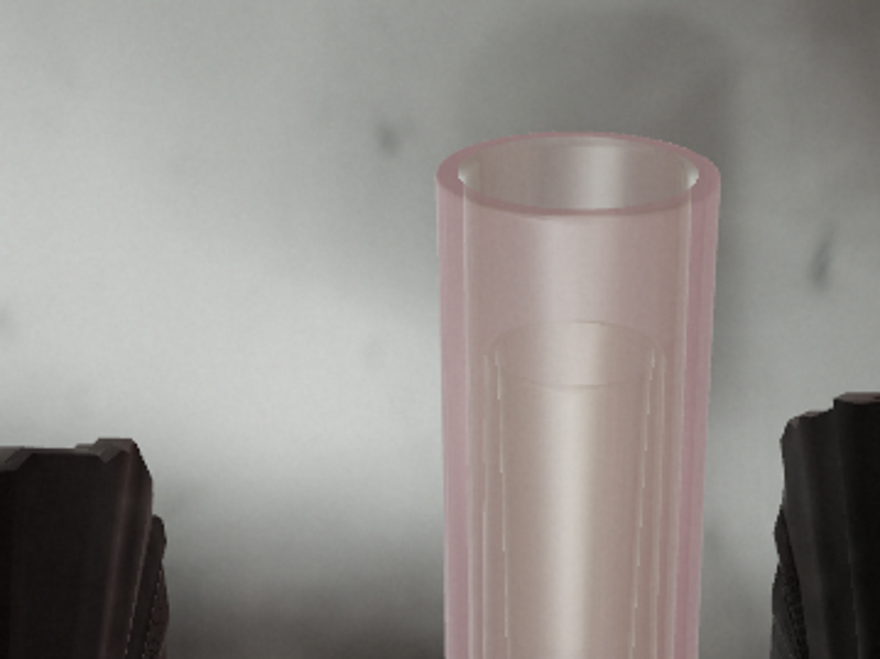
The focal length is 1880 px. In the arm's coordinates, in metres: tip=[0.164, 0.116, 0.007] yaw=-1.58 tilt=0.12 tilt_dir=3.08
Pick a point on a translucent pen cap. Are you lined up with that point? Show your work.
Translucent pen cap: at (591, 498)
Spot straight below the gripper: (457, 451)
Gap right in the image ≈ 0.007 m
Gap up in the image ≈ -0.001 m
Image right, in the arm's axes = (cos(yaw), sin(yaw)) = (cos(-1.58), sin(-1.58)) = (-0.009, -1.000)
Image up, in the arm's axes = (-sin(yaw), cos(yaw)) = (1.000, -0.009)
Move = gap right × image right + gap up × image up = 0.007 × (-0.009, -1.000) + (-0.001) × (1.000, -0.009) = (-0.001, -0.007) m
New position = tip + move = (0.164, 0.116) + (-0.001, -0.007) = (0.163, 0.109) m
Distance to move = √((-0.001)² + (-0.007)²) = 0.007 m
Lined up (within 0.02 m)? 0.007 < 0.02, so yes
